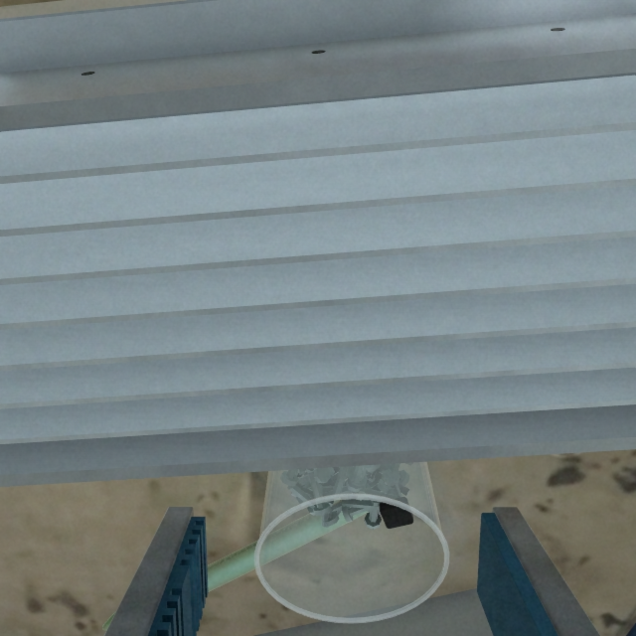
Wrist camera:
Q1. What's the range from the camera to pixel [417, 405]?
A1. Pixel [417, 405] sits about 0.141 m away.

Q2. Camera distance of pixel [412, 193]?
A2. It's roughly 0.115 m from the lens.

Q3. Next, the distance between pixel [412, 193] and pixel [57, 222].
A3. Looks like 0.062 m.

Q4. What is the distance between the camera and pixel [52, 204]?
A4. Approximately 0.126 m.

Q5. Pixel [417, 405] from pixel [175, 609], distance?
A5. About 0.061 m, straight-line.

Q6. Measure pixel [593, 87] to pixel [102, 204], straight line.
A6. Roughly 0.093 m.

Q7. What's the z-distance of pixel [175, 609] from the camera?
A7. About 0.125 m.

